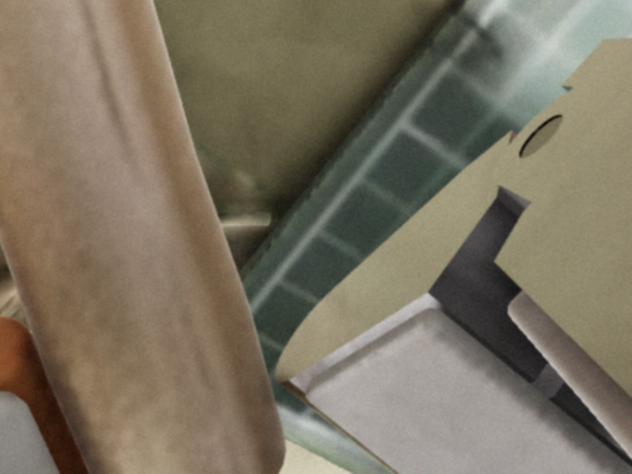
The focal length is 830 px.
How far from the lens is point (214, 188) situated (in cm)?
15.6

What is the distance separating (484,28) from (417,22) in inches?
0.45

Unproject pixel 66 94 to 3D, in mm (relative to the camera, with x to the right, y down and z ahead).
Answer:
(-22, -13, 71)

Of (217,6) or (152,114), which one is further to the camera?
(217,6)

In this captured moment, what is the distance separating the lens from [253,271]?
15.9 cm

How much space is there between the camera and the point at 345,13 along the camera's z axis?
0.480ft

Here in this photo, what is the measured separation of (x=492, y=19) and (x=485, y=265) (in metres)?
0.079

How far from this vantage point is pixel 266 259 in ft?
0.520

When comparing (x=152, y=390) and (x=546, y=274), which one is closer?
(x=546, y=274)

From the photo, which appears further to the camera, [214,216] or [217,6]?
[217,6]

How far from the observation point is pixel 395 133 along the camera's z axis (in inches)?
6.02

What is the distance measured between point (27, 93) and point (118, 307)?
23mm

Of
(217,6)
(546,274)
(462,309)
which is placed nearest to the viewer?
(546,274)

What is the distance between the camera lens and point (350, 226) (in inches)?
6.27

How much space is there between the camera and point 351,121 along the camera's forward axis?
0.512ft

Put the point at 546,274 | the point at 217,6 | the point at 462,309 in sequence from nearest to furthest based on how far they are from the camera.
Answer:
the point at 546,274 → the point at 462,309 → the point at 217,6

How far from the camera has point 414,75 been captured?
14.9 centimetres

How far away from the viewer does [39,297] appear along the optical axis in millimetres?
81

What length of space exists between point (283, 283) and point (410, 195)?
0.029m

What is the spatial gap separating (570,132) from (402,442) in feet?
0.120

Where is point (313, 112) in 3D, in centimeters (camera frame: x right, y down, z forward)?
(-0.1, -2.3, 15.3)

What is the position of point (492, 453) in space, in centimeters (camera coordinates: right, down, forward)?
(1.7, 2.1, 8.6)
